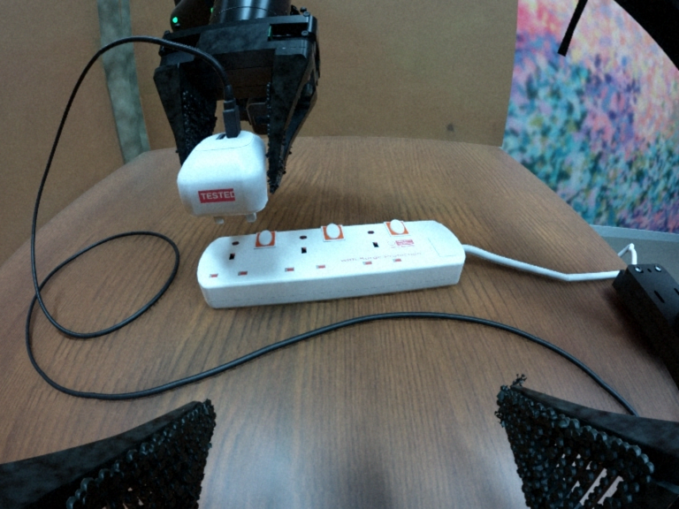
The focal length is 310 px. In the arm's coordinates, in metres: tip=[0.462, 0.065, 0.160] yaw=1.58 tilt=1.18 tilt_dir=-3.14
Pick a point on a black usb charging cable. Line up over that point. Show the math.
Black usb charging cable: at (104, 332)
Spot straight below the gripper: (352, 469)
Offset right in the picture ≈ -0.182 m
Offset up in the picture ≈ 0.075 m
Picture right, in the arm's axes = (cos(yaw), sin(yaw)) = (cos(1.58), sin(1.58)) = (-0.009, 1.000)
Picture up, in the arm's axes = (-sin(yaw), cos(yaw)) = (-1.000, -0.009)
Move = offset right × picture right + offset up × picture up = -0.182 × (-0.009, 1.000) + 0.075 × (-1.000, -0.009) = (-0.073, -0.183) m
New position = tip + move = (0.462, 0.065) + (-0.073, -0.183) = (0.389, -0.118) m
Length of the move = √((-0.073)² + (-0.183)²) = 0.197 m
Lined up before the move (within 0.02 m)? 0.197 ≥ 0.02, so no
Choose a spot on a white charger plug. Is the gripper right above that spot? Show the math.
White charger plug: at (221, 185)
Spot straight below the gripper: (352, 469)
Offset right in the picture ≈ -0.065 m
Offset up in the picture ≈ 0.103 m
Picture right, in the arm's axes = (cos(yaw), sin(yaw)) = (cos(1.58), sin(1.58)) = (-0.009, 1.000)
Picture up, in the arm's axes = (-sin(yaw), cos(yaw)) = (-1.000, -0.009)
Move = offset right × picture right + offset up × picture up = -0.065 × (-0.009, 1.000) + 0.103 × (-1.000, -0.009) = (-0.102, -0.066) m
New position = tip + move = (0.462, 0.065) + (-0.102, -0.066) = (0.360, -0.001) m
Length of the move = √((-0.102)² + (-0.066)²) = 0.121 m
Lined up (within 0.02 m)? 0.121 ≥ 0.02, so no
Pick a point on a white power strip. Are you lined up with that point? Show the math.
White power strip: at (387, 245)
Spot straight below the gripper: (352, 469)
Offset right in the picture ≈ 0.032 m
Offset up in the picture ≈ 0.152 m
Picture right, in the arm's axes = (cos(yaw), sin(yaw)) = (cos(1.58), sin(1.58)) = (-0.009, 1.000)
Picture up, in the arm's axes = (-sin(yaw), cos(yaw)) = (-1.000, -0.009)
Move = offset right × picture right + offset up × picture up = 0.032 × (-0.009, 1.000) + 0.152 × (-1.000, -0.009) = (-0.152, 0.031) m
New position = tip + move = (0.462, 0.065) + (-0.152, 0.031) = (0.310, 0.096) m
Length of the move = √((-0.152)² + 0.031²) = 0.155 m
Lined up (within 0.02 m)? 0.155 ≥ 0.02, so no
